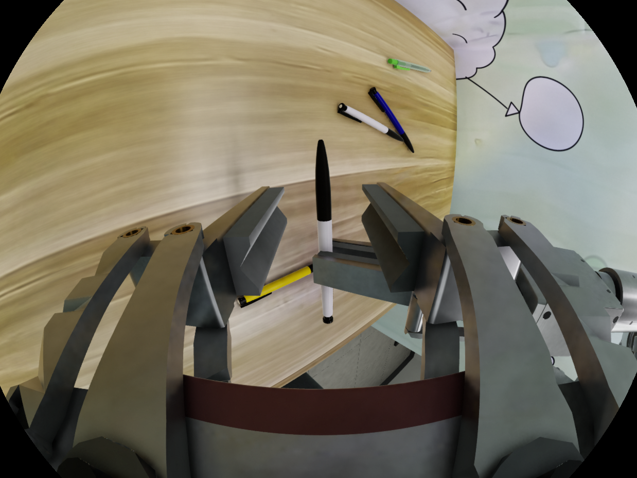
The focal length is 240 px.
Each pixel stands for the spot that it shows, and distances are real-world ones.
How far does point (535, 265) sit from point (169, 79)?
224 mm

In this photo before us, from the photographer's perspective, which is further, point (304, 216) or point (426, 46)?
point (426, 46)

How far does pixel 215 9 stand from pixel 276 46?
71mm

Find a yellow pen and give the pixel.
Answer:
[242,302]

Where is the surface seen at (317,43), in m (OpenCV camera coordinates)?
(-0.001, -0.211, 0.199)

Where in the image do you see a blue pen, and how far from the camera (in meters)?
[372,94], 0.265 meters

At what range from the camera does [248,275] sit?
0.066m

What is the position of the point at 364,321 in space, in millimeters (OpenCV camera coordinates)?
(86, 152, 420)

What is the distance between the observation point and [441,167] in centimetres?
46.6

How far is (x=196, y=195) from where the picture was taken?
17.8 cm

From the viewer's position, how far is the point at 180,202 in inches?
6.70

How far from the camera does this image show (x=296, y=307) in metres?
0.292

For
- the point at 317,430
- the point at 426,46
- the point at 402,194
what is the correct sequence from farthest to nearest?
the point at 426,46
the point at 402,194
the point at 317,430

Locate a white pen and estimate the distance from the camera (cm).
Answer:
(324, 185), 14.4 cm

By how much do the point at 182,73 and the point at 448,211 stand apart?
627 mm

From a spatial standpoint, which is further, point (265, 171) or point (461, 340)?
point (265, 171)

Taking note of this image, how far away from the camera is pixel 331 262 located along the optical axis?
149mm

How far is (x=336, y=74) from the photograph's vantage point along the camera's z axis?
0.228 meters

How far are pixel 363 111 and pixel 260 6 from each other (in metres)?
0.177

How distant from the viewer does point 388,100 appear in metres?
0.295
